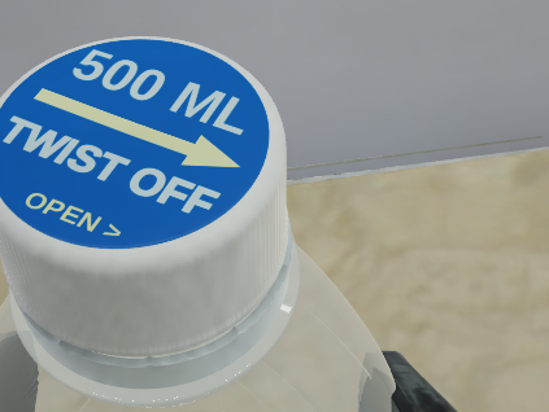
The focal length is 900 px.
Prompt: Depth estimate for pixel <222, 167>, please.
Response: 82mm.

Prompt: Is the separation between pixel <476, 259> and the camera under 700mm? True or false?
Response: True.

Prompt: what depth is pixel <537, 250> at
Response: 335mm.

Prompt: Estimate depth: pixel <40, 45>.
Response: 298mm.

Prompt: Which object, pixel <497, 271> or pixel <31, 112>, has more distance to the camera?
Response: Pixel <497, 271>.

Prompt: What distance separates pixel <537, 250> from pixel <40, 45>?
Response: 192mm.

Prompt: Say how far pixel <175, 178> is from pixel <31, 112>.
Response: 16mm.

